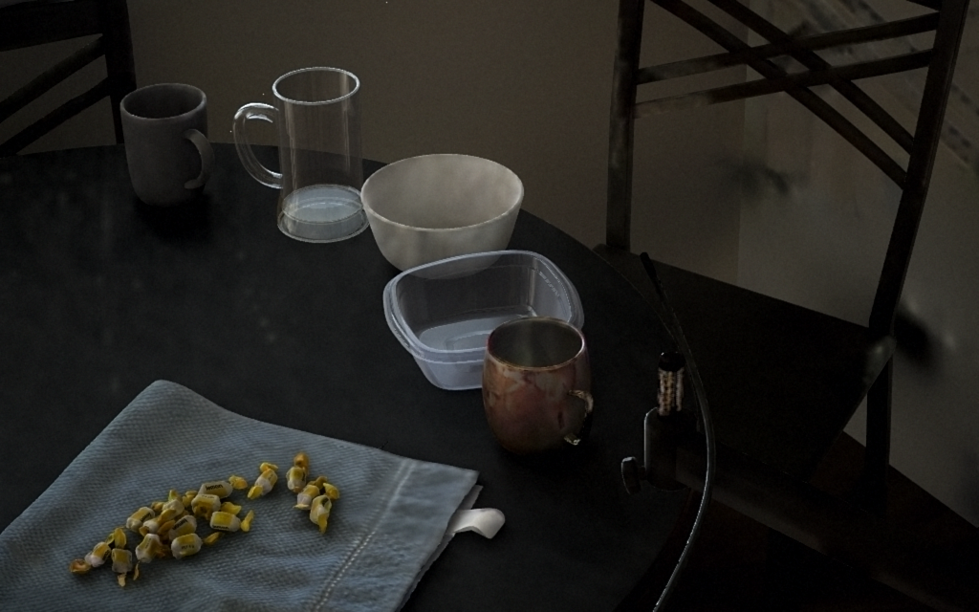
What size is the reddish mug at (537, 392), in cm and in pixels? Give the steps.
Actual size ≈ 12.2 cm
Edge pixels: (531, 316), (542, 456)
Size in the image = √((542 - 531)² + (456 - 316)²) = 140 px
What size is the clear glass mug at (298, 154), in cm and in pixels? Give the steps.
Actual size ≈ 17.1 cm
Edge pixels: (294, 70), (304, 240)
Size in the image = √((304 - 294)² + (240 - 70)²) = 170 px
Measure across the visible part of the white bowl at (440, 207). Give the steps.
Actual size ≈ 15.7 cm
Edge pixels: (369, 222), (523, 189)
Size in the image = √((523 - 369)² + (222 - 189)²) = 157 px
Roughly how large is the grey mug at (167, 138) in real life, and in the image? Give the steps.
Actual size ≈ 13.1 cm
Edge pixels: (160, 84), (176, 206)
Size in the image = √((176 - 160)² + (206 - 84)²) = 123 px
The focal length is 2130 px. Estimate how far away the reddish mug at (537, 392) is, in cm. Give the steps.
Distance = focal length · actual size / size in the image = 2130 · 12.2 / 140 = 185.6 cm
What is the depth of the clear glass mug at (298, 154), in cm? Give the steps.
Distance = focal length · actual size / size in the image = 2130 · 17.1 / 170 = 214.3 cm
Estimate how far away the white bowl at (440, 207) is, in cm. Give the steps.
Distance = focal length · actual size / size in the image = 2130 · 15.7 / 157 = 213.0 cm
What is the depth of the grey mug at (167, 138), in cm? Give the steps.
Distance = focal length · actual size / size in the image = 2130 · 13.1 / 123 = 226.9 cm
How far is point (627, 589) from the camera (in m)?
1.670
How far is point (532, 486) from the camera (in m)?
1.789
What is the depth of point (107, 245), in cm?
215.0
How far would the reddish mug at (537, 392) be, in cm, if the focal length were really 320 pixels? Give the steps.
Distance = focal length · actual size / size in the image = 320 · 12.2 / 140 = 27.9 cm
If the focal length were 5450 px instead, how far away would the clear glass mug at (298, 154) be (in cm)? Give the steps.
Distance = focal length · actual size / size in the image = 5450 · 17.1 / 170 = 548.2 cm
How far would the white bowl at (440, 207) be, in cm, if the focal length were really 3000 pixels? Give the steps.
Distance = focal length · actual size / size in the image = 3000 · 15.7 / 157 = 300.0 cm
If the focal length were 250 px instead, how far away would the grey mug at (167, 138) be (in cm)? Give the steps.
Distance = focal length · actual size / size in the image = 250 · 13.1 / 123 = 26.6 cm
